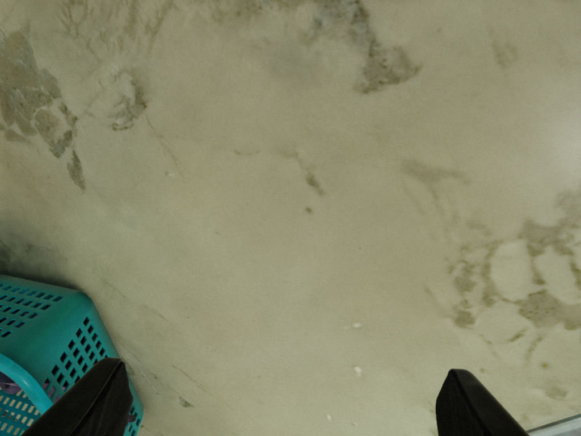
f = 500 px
[INFO] the point at column 485, row 183 forward separation from the jaw tips along the approach axis (centimetres): 16.0
[INFO] jaw tip to the teal plastic basket located at column 35, row 352 distance (centimetres): 36.0
[INFO] lateral gap from the gripper to the point at column 168, row 24 (centimetres; count right as positive): -7.0
[INFO] jaw tips to the point at column 168, row 24 forward along the approach axis (centimetres): 21.7
[INFO] the point at column 511, row 213 depth (from camera) (centimetres): 26.2
